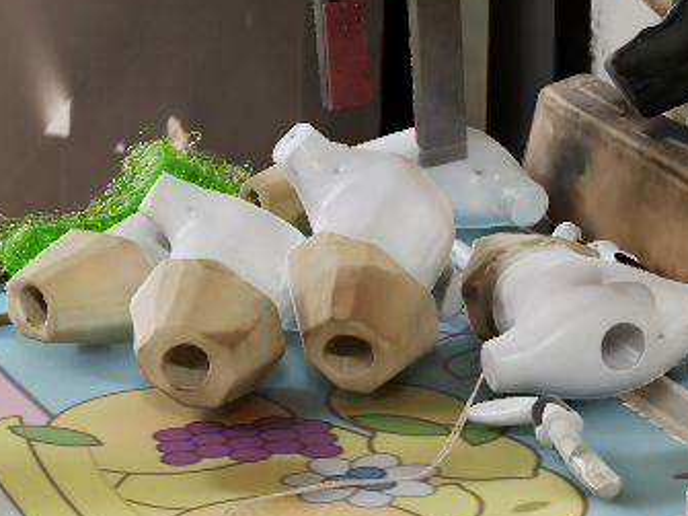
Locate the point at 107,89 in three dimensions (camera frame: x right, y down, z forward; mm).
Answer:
(-105, -75, 1820)

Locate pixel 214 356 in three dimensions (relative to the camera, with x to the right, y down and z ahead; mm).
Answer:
(-41, 31, 1289)

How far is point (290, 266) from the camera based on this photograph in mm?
1326

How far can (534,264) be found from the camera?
1332mm

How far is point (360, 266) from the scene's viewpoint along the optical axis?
131.3cm

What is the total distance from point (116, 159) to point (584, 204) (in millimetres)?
394

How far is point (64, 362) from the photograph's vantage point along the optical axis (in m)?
1.365

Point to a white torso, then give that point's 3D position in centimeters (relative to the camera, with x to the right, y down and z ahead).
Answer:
(366, 245), at (0.7, -0.4, 132.0)

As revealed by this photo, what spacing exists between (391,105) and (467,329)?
26.7 centimetres

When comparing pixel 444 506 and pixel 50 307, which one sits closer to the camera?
pixel 444 506

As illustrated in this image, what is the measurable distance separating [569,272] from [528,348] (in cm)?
3.6

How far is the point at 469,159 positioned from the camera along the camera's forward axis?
1.484 m

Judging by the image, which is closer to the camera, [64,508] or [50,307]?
[64,508]

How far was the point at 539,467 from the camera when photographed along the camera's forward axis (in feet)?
4.092

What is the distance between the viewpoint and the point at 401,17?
5.351 ft

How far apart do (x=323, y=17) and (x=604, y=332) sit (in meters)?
0.267

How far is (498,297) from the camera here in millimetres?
1337
